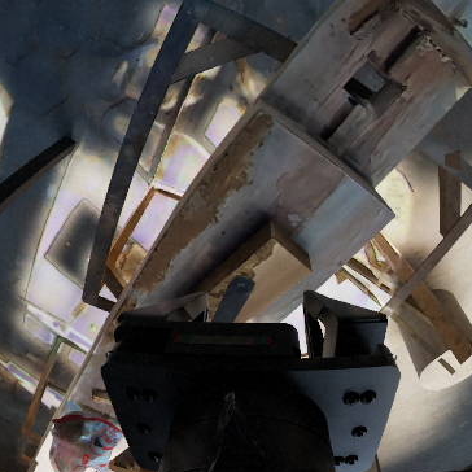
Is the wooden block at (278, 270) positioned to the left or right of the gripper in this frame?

Right.

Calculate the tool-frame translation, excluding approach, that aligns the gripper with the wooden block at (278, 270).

Right by 1.7 cm / down by 3.3 cm.

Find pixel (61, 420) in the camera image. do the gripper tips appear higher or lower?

Higher.

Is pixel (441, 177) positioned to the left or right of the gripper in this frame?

Right.

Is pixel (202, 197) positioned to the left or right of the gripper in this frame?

Left.

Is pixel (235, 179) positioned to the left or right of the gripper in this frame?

Left.

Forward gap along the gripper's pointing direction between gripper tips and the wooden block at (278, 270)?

12.2 cm.

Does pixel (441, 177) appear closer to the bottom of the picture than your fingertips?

No.

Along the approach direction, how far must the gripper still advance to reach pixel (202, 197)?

13.4 cm.

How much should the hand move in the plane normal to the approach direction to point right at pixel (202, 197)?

Left by 5.4 cm / up by 3.7 cm.

